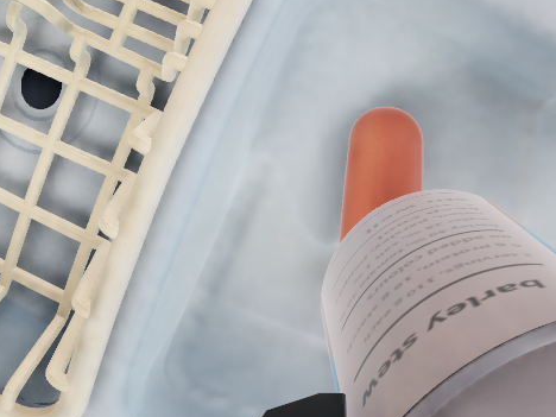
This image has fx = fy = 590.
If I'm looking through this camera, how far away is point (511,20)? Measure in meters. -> Around 0.15 m
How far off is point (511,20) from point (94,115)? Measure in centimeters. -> Around 15 cm
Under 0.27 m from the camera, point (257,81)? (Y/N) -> Y
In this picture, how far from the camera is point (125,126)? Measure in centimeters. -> Around 21 cm
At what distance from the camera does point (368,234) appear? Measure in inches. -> Around 5 in
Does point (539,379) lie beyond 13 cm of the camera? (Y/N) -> N
